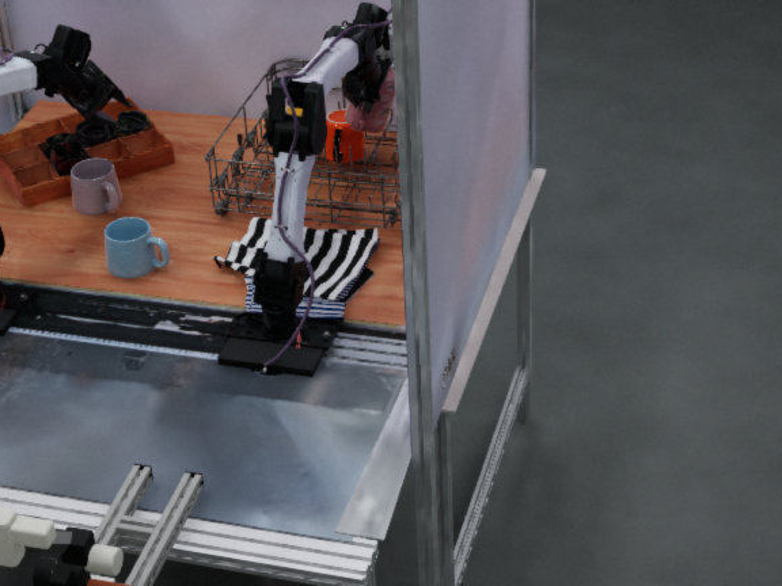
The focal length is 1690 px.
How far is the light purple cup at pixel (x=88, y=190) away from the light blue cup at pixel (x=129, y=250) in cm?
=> 26 cm
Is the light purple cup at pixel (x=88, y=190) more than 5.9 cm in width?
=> yes
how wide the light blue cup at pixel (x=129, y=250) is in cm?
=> 13 cm
